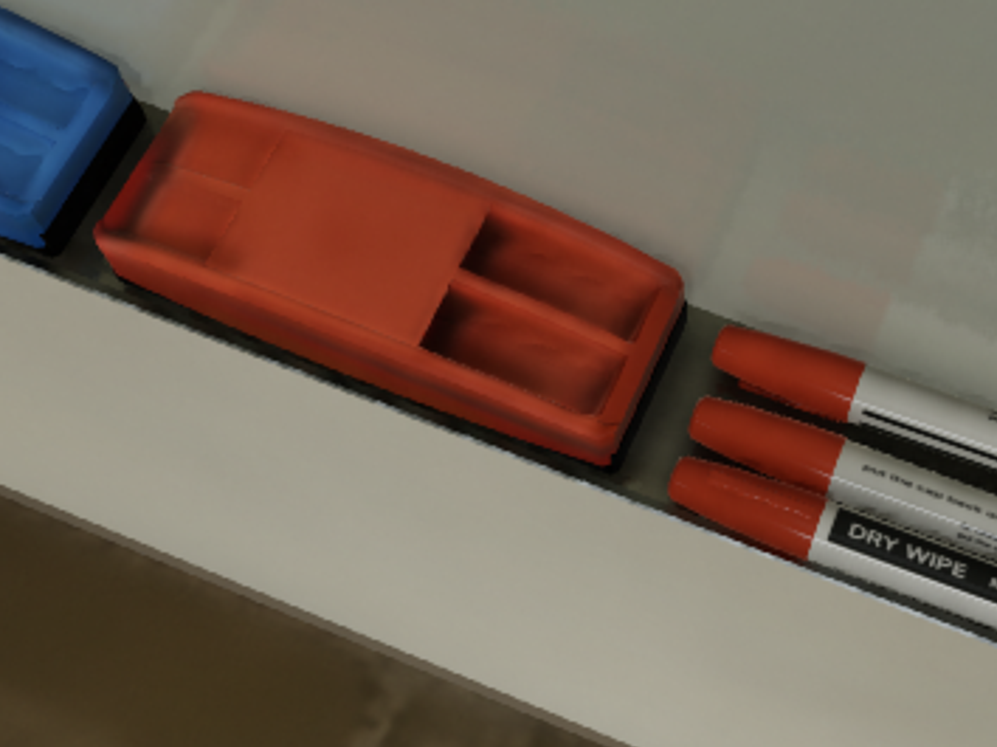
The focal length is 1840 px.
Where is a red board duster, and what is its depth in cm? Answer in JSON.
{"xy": [573, 336], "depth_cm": 47.4}
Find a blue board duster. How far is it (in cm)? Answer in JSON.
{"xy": [35, 142], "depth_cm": 50.4}
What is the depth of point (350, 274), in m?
0.472
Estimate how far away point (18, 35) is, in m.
0.509
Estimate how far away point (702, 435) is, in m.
0.477
